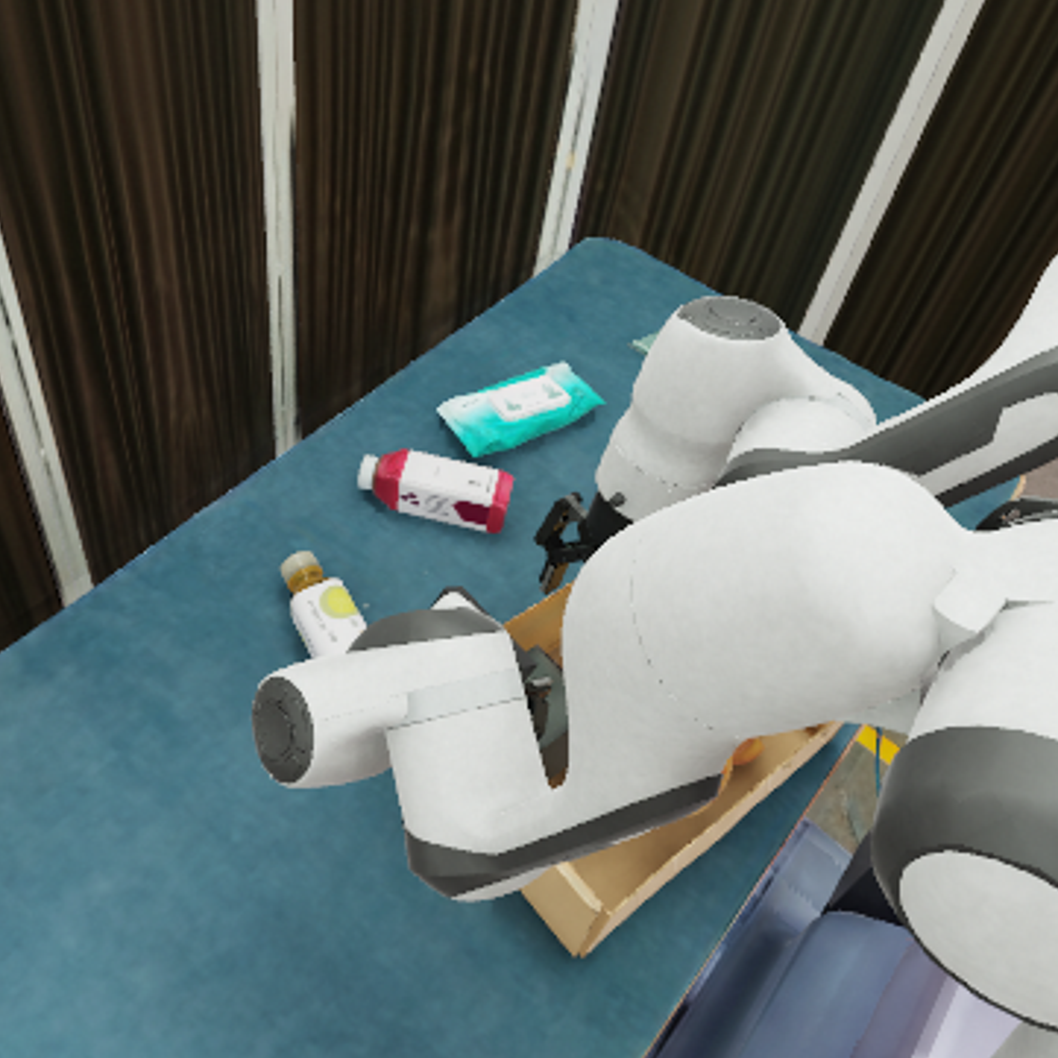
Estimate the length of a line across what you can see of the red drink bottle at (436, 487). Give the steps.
True size ≈ 16.1 cm
Edge pixels: (372, 473), (506, 504)
Size in the image = sqrt((506 - 372)^2 + (504 - 473)^2) = 138 px
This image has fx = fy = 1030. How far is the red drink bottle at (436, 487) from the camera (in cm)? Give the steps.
Distance = focal length * true size / size in the image = 1030 * 16.1 / 138 = 120.2 cm
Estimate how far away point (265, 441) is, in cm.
191.9
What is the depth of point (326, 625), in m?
1.061
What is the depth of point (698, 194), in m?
1.886
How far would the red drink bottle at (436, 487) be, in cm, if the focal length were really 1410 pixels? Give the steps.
Distance = focal length * true size / size in the image = 1410 * 16.1 / 138 = 164.5 cm
